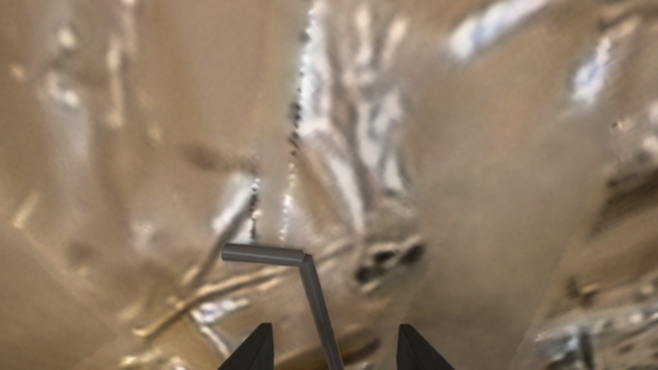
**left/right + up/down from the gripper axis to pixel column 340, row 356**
Right: 0.2 centimeters, down: 1.2 centimeters

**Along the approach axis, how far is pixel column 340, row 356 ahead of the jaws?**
Approximately 0.6 centimeters

